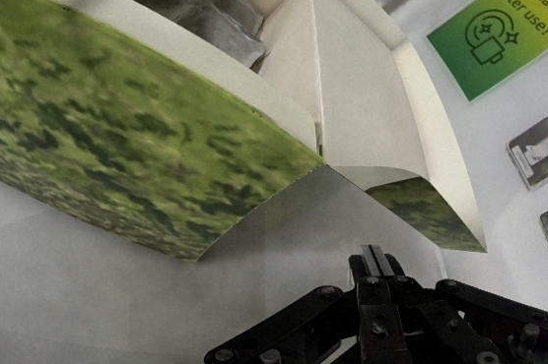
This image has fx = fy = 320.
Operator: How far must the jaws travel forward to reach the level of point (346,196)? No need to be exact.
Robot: 7 in
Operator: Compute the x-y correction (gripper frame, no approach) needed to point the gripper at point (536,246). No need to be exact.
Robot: right: 11 in / down: 3 in
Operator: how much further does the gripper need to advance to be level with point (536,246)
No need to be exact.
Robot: 6 in
